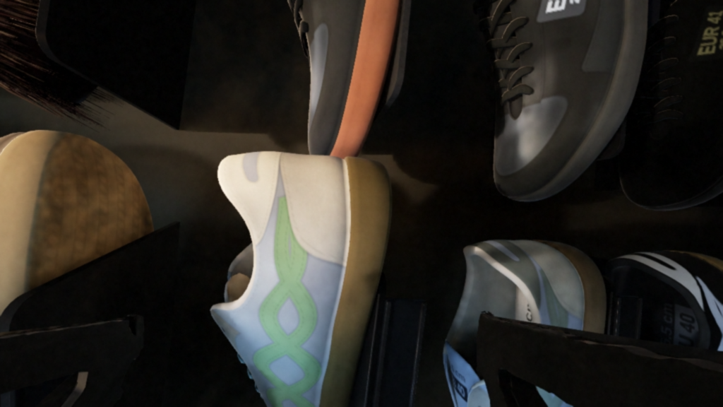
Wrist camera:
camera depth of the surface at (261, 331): 5.1 in
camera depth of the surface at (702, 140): 8.6 in
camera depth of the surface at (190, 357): 9.2 in
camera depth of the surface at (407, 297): 11.0 in
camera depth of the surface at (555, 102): 7.0 in
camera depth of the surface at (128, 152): 8.8 in
